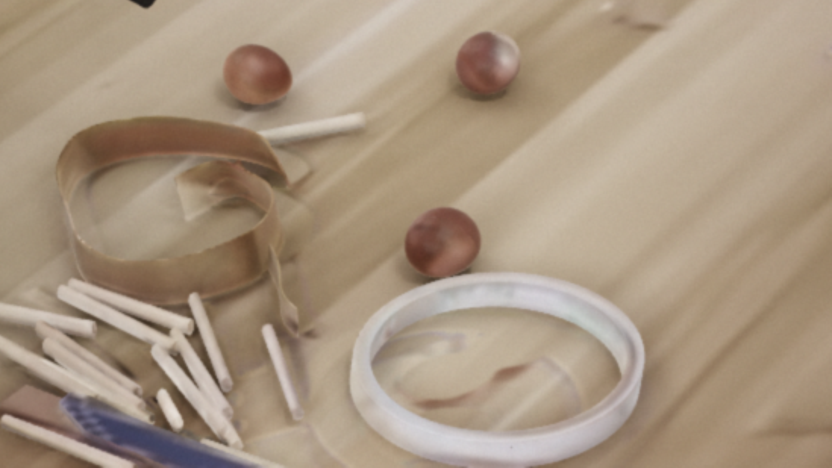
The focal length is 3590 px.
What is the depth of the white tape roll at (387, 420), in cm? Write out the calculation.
Real size ~ 9.1 cm
Opposite edges: (350, 370), (642, 370)
Size in the image = 642 - 350 = 292 px
Depth = focal length * real size / size in the image = 3590 * 9.1 / 292 = 111.9 cm
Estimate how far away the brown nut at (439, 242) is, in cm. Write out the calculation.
Real size ~ 2.6 cm
Opposite edges: (404, 242), (481, 242)
Size in the image = 481 - 404 = 77 px
Depth = focal length * real size / size in the image = 3590 * 2.6 / 77 = 121.2 cm
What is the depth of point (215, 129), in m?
1.24
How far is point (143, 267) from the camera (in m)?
1.16
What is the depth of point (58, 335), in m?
1.15
